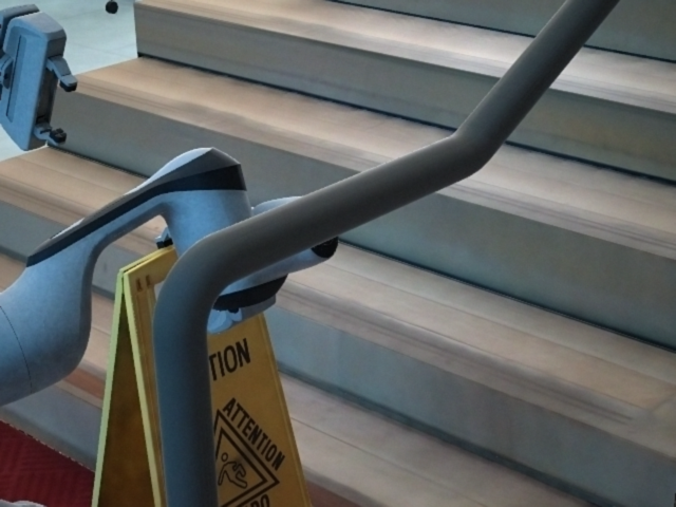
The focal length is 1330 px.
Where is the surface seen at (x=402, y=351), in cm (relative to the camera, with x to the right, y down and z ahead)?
(11.2, 16.8, 228.2)

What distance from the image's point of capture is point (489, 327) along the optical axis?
2.36 metres

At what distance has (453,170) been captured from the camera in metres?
1.24

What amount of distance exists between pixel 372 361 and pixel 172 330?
51.94 inches

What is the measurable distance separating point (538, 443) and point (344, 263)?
2.150 feet

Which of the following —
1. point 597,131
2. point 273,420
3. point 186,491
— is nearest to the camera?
point 186,491

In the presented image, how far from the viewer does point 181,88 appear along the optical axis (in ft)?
10.53

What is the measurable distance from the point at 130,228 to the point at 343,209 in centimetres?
36.8

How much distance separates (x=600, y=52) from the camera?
2.88 meters

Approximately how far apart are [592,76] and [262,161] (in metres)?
0.71

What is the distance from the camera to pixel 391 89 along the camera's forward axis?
2920mm

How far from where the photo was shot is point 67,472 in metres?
2.48

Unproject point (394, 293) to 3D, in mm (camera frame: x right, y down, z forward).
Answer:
(106, 74, 2498)

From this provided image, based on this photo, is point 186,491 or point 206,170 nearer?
point 186,491

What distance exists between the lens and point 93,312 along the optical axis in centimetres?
278.4

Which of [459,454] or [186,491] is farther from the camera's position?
[459,454]

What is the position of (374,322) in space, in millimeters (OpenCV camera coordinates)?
(65, 124, 2385)

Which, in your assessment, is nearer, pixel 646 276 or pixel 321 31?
pixel 646 276

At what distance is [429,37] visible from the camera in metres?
3.03

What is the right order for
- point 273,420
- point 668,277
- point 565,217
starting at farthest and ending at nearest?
point 565,217, point 668,277, point 273,420

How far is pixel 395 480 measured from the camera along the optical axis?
7.152 ft

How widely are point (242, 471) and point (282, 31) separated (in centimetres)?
152.6

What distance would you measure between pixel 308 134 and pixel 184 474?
1840 millimetres
